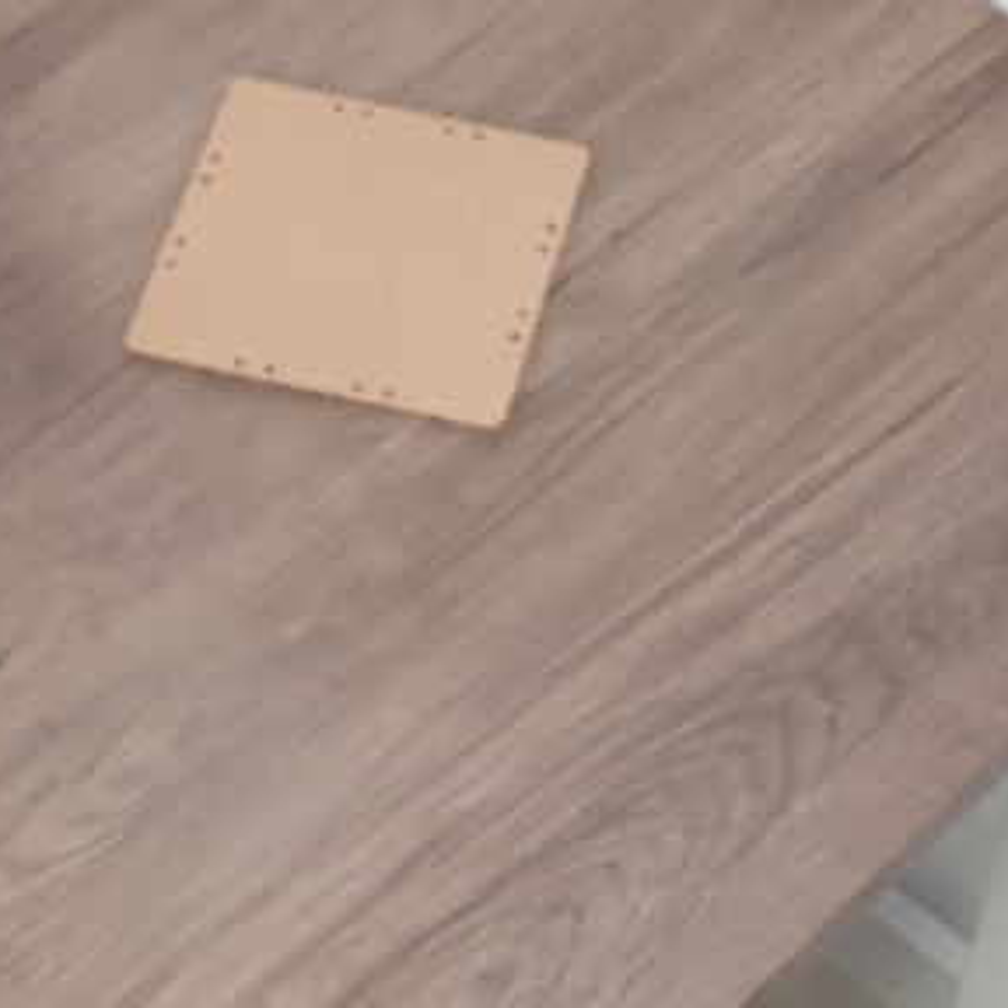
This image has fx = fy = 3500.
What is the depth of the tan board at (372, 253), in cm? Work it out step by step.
True span ~ 14.8 cm
Edge pixels: (178, 212), (545, 290)
Span in the image = sqrt((545 - 178)**2 + (290 - 212)**2) = 375 px
Depth = focal length * true span / span in the image = 3500 * 14.8 / 375 = 138.1 cm
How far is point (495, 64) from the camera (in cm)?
142.3
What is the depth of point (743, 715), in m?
1.233
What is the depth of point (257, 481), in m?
1.293
